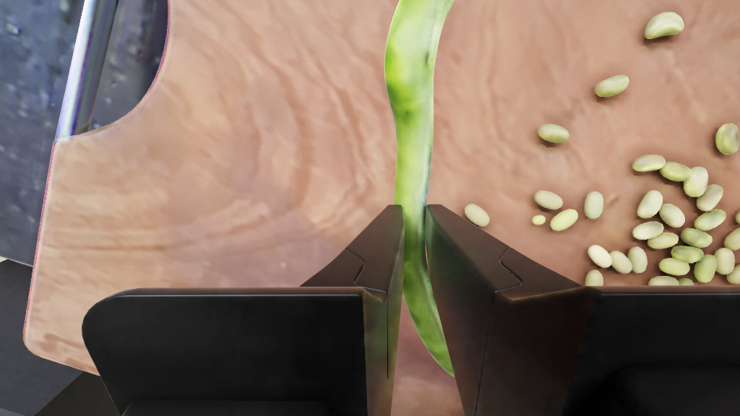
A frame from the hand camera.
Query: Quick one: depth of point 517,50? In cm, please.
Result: 14.4 cm or so.
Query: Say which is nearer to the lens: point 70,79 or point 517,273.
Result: That's point 517,273.
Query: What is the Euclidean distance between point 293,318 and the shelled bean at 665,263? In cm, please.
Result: 17.8 cm
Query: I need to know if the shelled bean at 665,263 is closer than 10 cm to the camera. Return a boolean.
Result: False
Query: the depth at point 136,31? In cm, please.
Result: Point 136,31 sits about 17.1 cm away.
